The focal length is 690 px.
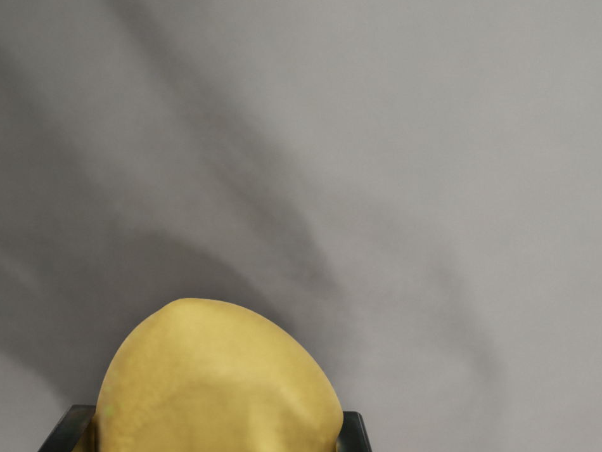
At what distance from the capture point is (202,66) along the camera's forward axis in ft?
0.475

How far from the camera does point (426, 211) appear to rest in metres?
0.162

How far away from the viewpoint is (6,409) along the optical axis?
188 mm

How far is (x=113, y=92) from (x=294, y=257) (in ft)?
0.185

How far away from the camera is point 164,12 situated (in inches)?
5.49

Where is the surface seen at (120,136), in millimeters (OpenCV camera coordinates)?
(-40, -20, 152)

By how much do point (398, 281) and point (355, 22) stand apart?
6.4 centimetres

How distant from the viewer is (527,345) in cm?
18.2

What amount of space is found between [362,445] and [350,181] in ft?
0.189

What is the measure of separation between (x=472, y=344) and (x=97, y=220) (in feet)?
0.327

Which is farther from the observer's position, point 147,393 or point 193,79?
point 193,79

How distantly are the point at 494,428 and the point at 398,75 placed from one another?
0.107 m

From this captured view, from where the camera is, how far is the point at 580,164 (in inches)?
6.20

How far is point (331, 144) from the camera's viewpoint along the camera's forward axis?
0.504ft

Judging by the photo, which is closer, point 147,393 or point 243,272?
point 147,393

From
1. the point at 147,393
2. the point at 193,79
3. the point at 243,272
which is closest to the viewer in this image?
the point at 147,393

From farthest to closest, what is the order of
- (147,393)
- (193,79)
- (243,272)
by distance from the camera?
(243,272) → (193,79) → (147,393)

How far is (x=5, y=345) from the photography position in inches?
7.01

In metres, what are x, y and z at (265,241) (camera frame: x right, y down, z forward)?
(-0.008, 0.004, 0.165)

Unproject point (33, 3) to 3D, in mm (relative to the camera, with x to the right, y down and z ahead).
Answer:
(-53, -44, 138)

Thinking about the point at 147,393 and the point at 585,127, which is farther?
the point at 585,127

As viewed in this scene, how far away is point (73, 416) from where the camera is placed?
0.144 metres
